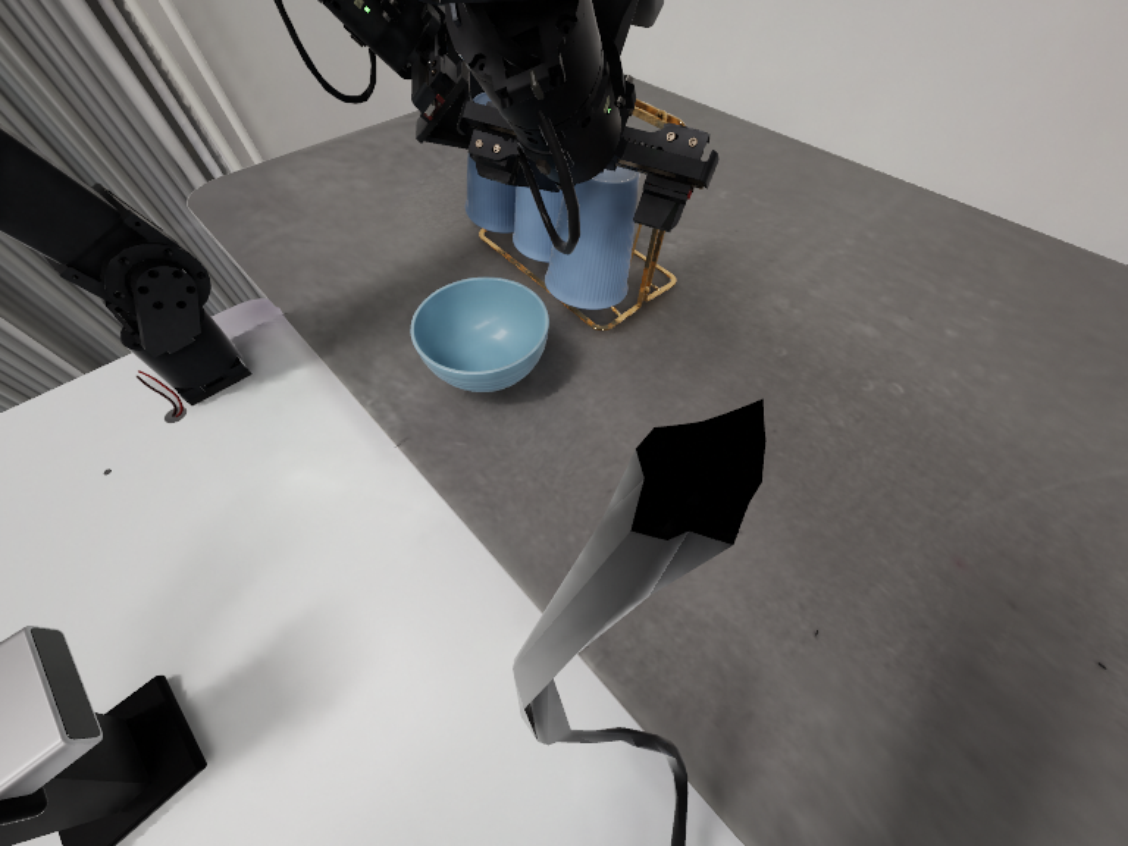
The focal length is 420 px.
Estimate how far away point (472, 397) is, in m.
0.394
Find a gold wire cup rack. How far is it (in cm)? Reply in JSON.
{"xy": [649, 262], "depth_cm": 41.0}
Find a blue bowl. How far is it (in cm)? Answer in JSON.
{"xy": [473, 345], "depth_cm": 42.1}
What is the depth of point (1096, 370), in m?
0.422
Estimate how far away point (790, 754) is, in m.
0.252
